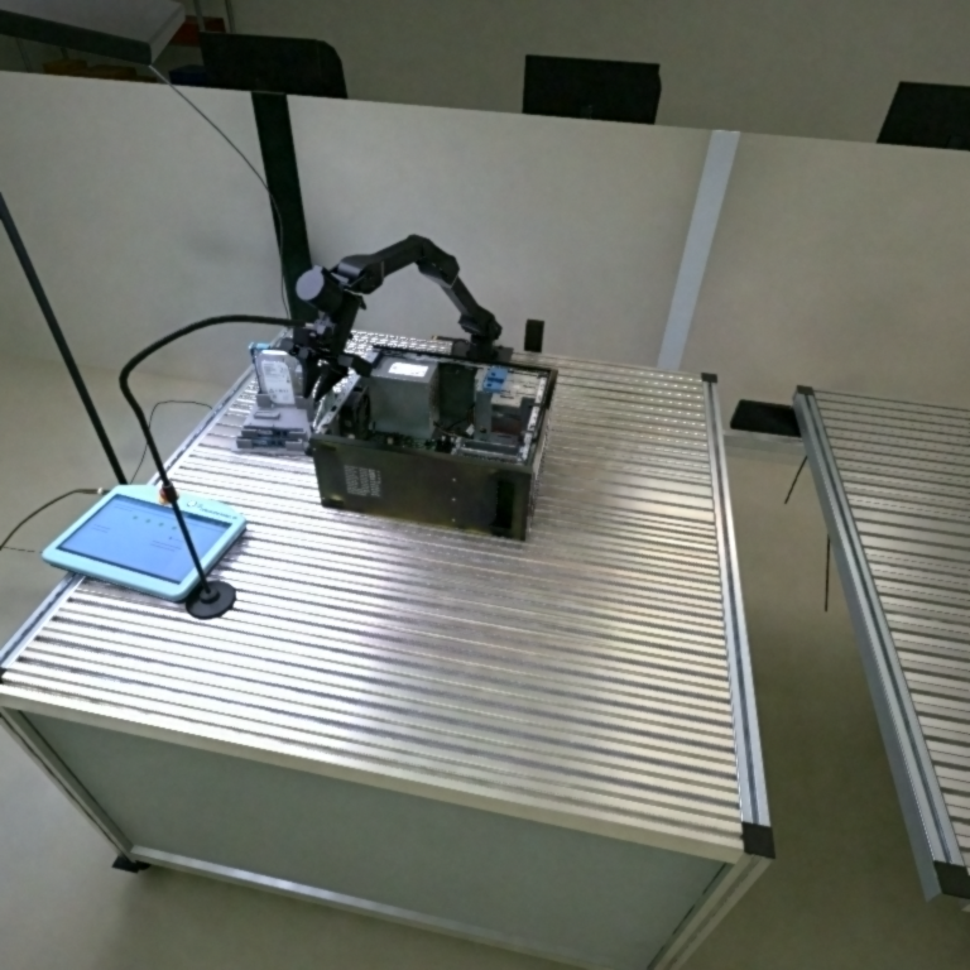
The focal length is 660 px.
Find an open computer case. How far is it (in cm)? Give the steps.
Location: (411, 461)
Endpoints: (322, 418), (545, 456)
Apparent size = sqrt((545 - 322)^2 + (456 - 418)^2) = 226 px
Real size ≈ 43.1 cm
Distance from the camera = focal length * real size / apparent size = 660 * 43.1 / 226 = 125.9 cm
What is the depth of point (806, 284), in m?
2.266
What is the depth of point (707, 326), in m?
2.431
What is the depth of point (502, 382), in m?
1.394
